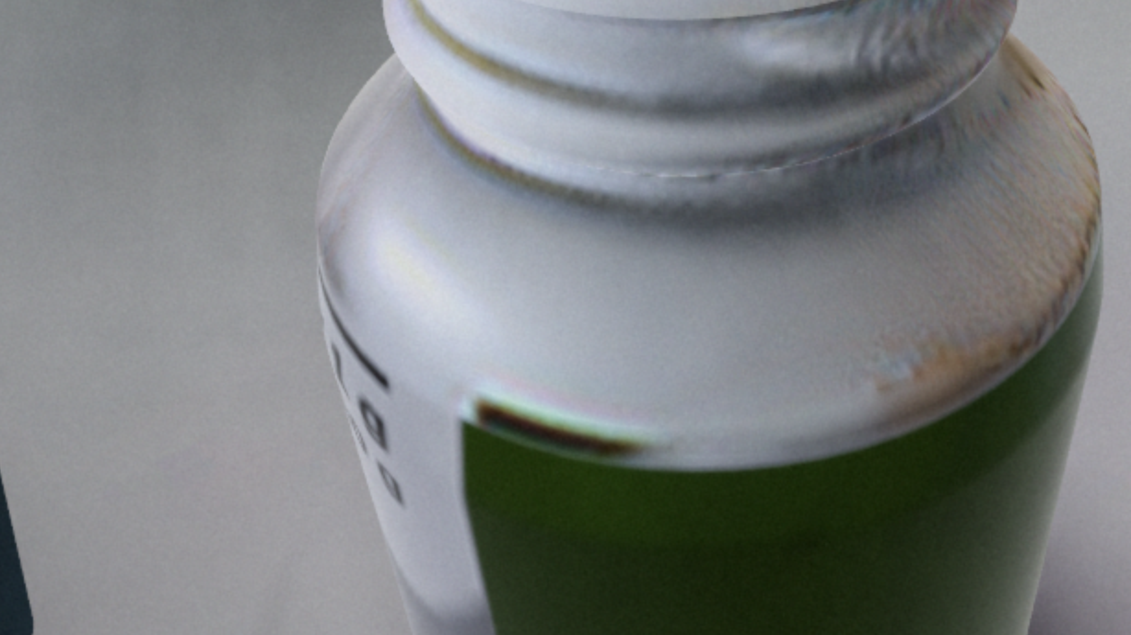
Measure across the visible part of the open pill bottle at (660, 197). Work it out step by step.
Real size ≈ 4.5 cm
Edge pixels: (316, 197), (1101, 197)
Apparent size = 1101 − 316 = 785 px
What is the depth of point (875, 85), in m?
0.06
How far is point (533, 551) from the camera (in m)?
0.07
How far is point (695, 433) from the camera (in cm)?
6.6
